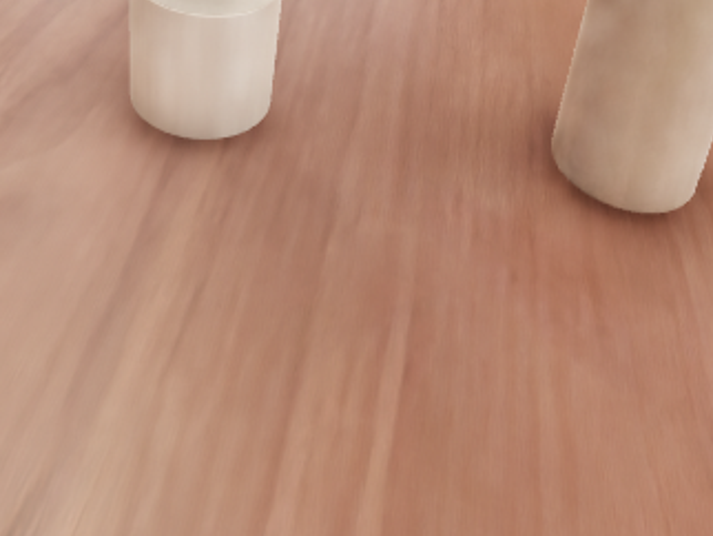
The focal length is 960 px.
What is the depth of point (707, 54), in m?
0.18
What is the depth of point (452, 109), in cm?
21.1
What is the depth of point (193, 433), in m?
0.14
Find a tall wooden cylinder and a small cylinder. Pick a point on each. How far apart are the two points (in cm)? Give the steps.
Tall wooden cylinder: at (660, 102), depth: about 18.0 cm
Small cylinder: at (187, 71), depth: about 17.9 cm
Gap in the image plane: about 8.9 cm
Depth gap = 18.0 - 17.9 = 0.1 cm
Straight-line distance = sqrt(gap in the image plane^2 + depth gap^2) = sqrt(8.9^2 + 0.1^2) = 8.9 cm
